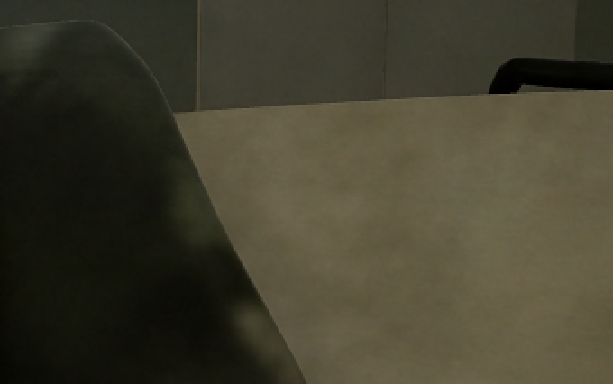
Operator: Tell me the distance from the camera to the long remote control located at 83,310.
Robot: Relative to the camera, the long remote control located at 83,310 sits at a depth of 1.026 m.
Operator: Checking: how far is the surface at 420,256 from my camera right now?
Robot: Along the camera's viewing axis, the surface at 420,256 is 1.102 m out.
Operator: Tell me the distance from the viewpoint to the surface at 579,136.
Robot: The surface at 579,136 sits 1.140 m from the camera.
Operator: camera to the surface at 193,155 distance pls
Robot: The camera is separated from the surface at 193,155 by 1.129 m.
